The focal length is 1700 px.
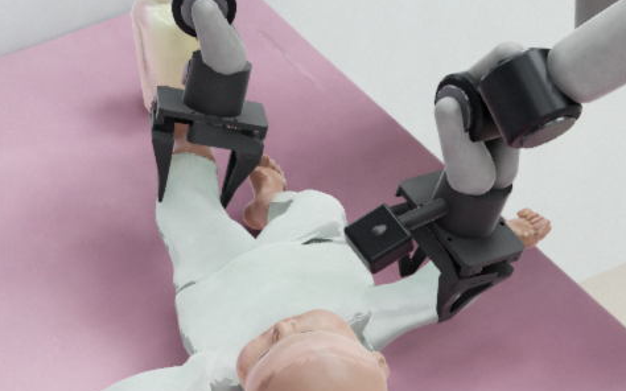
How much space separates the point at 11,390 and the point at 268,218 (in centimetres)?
30.1

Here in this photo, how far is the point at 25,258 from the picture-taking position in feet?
5.624

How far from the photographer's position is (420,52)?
93.69 inches

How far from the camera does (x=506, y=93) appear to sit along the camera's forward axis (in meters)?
1.287

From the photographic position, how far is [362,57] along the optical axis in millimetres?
2334

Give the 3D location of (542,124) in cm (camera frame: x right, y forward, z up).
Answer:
(17.2, 128.3, 5.3)

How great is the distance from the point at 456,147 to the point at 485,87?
6.2cm

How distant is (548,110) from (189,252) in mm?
415

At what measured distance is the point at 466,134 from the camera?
1.340 metres

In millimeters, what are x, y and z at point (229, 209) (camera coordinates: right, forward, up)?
(-87, 1758, -14)

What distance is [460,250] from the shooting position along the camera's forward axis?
1.378 meters

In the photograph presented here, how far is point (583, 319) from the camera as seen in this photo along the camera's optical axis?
5.182 feet

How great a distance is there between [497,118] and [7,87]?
2.782 feet

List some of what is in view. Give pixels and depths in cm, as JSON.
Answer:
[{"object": "baby doll", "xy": [274, 321], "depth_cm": 142.7}]

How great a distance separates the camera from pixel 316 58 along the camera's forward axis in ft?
6.522
